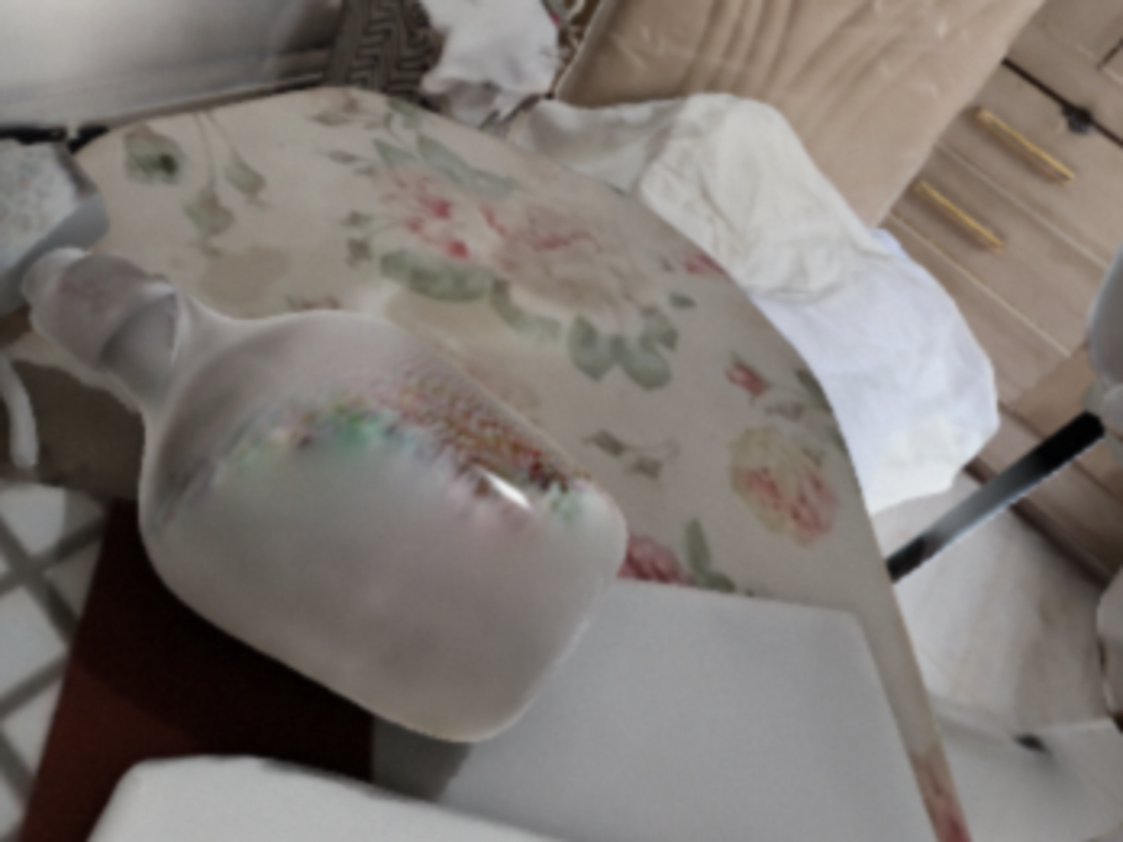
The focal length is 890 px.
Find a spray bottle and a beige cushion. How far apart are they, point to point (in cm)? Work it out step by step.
Spray bottle: at (424, 601), depth ≈ 20.2 cm
Beige cushion: at (901, 11), depth ≈ 101.9 cm
Offset across the image ≈ 62.2 cm
Depth offset = 101.9 - 20.2 = 81.7 cm
Total distance = sqrt(offset across the image^2 + depth offset^2) = sqrt(62.2^2 + 81.7^2) = 102.7 cm
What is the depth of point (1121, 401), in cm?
34.4
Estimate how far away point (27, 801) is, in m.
0.196
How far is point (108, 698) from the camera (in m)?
0.216
